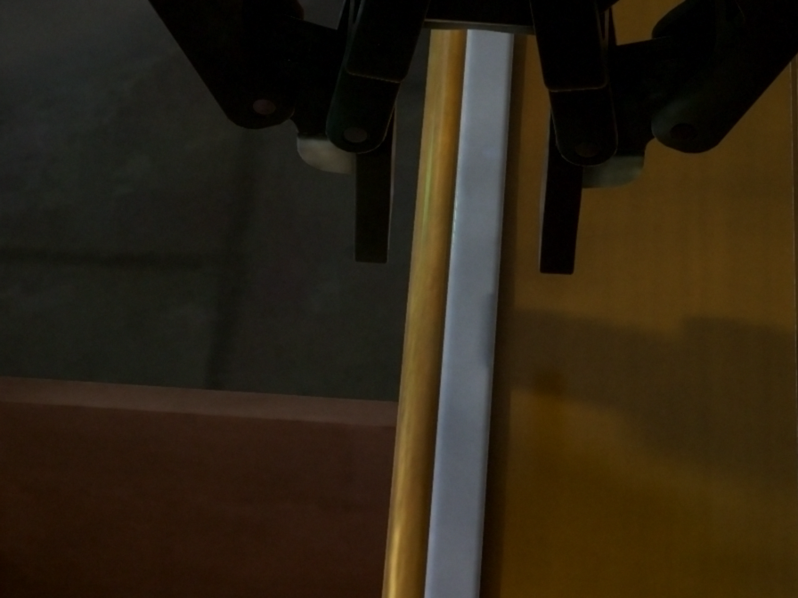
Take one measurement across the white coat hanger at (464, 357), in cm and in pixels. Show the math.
Physical size ≈ 1.1 cm
Opposite edges: (442, 356), (493, 359)
Size in pixels = √((493 − 442)² + (359 − 356)²) = 51 px
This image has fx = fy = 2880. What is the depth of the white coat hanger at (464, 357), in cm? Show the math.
Distance from the camera = focal length × physical size / size in pixels = 2880 × 1.1 / 51 = 62.1 cm
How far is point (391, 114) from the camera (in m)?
0.56
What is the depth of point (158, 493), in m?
1.05
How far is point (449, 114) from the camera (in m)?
0.67
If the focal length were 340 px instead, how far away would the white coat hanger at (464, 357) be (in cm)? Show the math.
Distance from the camera = focal length × physical size / size in pixels = 340 × 1.1 / 51 = 7.3 cm
